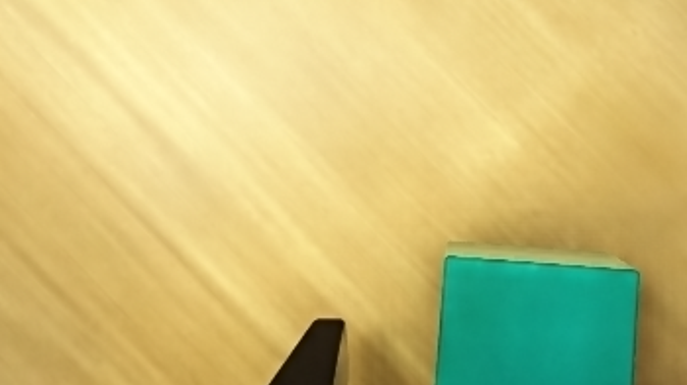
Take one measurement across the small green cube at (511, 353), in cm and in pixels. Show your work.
Actual span ≈ 2.5 cm
Edges: (438, 348), (633, 363)
Span in pixels = √((633 - 438)² + (363 - 348)²) = 196 px
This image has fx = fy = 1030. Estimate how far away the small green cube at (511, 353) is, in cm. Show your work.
Distance from the camera = focal length × actual span / span in pixels = 1030 × 2.5 / 196 = 13.1 cm
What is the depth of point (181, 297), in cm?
15.7
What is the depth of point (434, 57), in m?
0.161
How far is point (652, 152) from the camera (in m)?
0.159
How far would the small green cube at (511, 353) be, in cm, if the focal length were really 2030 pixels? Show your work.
Distance from the camera = focal length × actual span / span in pixels = 2030 × 2.5 / 196 = 25.9 cm
